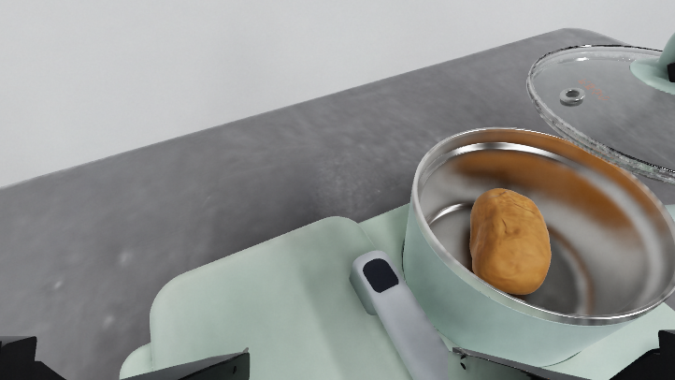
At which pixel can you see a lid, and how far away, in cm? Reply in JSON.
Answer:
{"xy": [656, 141], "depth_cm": 16.7}

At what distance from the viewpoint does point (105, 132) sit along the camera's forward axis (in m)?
0.467

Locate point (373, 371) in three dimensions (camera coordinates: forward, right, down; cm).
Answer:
(19.4, 2.1, 10.6)

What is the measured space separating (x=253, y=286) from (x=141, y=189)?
0.929 ft

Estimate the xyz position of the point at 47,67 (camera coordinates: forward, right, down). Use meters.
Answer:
(0.394, -0.335, -0.141)

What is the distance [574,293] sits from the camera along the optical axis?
0.256 meters

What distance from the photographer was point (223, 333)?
21.3 cm

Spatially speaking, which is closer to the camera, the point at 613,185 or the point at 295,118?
the point at 613,185

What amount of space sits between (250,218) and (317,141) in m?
0.159

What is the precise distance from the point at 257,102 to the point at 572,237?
0.457 m

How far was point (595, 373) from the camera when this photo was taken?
0.717 ft

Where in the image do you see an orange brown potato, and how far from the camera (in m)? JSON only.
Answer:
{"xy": [514, 240], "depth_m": 0.231}

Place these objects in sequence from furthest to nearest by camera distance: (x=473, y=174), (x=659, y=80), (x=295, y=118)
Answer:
1. (x=295, y=118)
2. (x=473, y=174)
3. (x=659, y=80)

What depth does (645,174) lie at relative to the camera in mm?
168

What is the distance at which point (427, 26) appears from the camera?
1.943ft

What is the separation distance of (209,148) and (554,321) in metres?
0.453

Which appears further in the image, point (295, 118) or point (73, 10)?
point (295, 118)

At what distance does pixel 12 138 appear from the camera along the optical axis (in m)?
0.424

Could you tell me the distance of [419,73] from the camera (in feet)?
2.041
